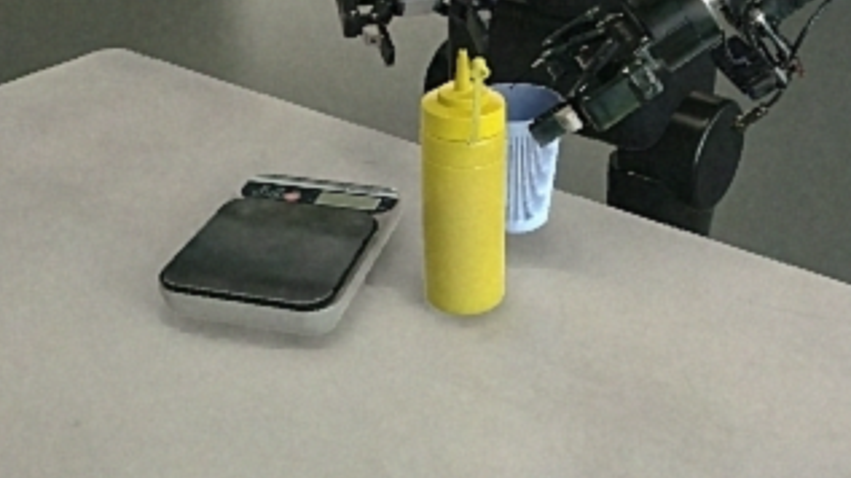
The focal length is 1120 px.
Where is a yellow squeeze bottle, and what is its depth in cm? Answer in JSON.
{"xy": [473, 186], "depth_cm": 80.6}
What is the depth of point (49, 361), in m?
0.808
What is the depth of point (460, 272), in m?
0.838
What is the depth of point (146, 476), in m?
0.701
